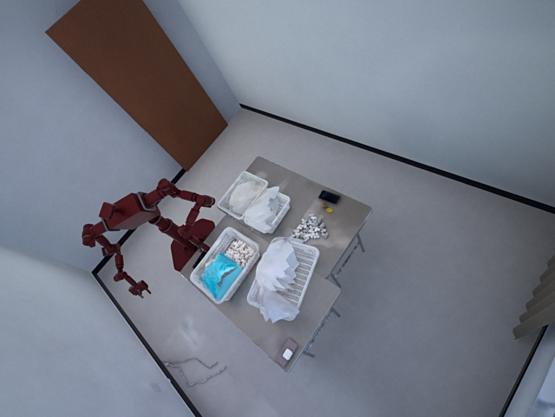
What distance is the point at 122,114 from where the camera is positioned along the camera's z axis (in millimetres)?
3380

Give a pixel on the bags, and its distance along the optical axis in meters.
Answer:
[274, 275], 1.991 meters

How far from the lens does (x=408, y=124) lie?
8.708 feet

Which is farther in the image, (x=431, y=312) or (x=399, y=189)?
(x=399, y=189)

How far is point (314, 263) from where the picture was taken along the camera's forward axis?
1991 mm

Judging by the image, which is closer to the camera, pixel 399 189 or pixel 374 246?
pixel 374 246

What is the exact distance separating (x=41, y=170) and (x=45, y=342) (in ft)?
5.73

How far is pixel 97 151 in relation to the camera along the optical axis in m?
3.35

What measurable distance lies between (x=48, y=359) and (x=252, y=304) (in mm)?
1366

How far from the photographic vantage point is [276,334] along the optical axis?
2.00 metres

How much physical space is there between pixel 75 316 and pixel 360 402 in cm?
245.6

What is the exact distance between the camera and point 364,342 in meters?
2.47

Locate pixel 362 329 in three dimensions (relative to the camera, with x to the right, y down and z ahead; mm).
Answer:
(693, 985, 2523)

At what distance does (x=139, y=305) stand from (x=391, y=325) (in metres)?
2.65

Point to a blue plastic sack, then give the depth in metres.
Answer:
(211,282), 2.127 metres

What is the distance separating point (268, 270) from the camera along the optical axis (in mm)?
2025

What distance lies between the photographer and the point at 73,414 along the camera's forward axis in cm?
174.7

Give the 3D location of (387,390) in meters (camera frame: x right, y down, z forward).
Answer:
(0.808, 1.332, 2.263)

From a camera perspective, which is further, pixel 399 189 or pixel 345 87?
pixel 399 189
